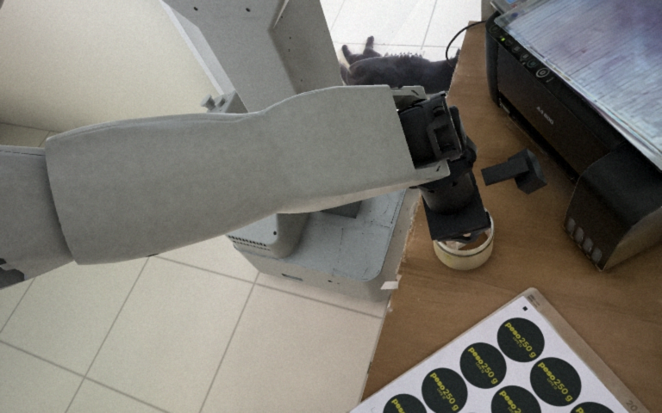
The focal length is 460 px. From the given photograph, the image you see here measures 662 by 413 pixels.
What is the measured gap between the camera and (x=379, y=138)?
392 millimetres

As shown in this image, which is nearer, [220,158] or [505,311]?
[220,158]

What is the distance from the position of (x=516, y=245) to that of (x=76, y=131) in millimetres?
612

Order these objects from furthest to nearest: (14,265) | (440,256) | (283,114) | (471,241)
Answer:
(440,256)
(471,241)
(283,114)
(14,265)

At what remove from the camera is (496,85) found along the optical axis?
77.3 cm

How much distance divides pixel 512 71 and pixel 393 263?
823 millimetres

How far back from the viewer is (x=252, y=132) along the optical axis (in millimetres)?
353

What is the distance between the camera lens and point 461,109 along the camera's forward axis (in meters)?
0.86

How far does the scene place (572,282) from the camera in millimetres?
662

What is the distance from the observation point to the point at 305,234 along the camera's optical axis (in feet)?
4.65

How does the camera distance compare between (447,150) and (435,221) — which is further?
(435,221)

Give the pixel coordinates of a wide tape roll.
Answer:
(468, 259)

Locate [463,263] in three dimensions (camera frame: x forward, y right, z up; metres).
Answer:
(0.688, 0.197, -0.085)

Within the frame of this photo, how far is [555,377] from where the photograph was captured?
0.61 metres

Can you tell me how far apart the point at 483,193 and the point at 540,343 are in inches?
9.90

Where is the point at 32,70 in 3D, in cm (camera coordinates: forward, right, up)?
(185.5, -119.8, 54.5)

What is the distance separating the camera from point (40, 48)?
167.8cm

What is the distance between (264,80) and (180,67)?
0.72 metres
